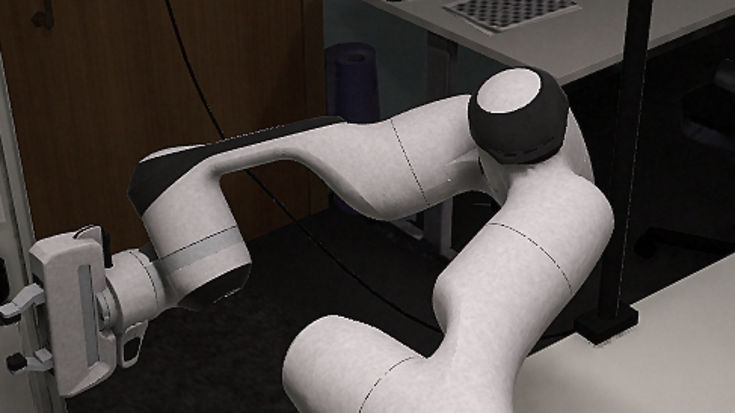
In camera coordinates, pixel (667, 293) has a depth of 1.82 meters.
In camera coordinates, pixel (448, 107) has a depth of 1.26 meters.
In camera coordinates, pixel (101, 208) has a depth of 2.94 meters.
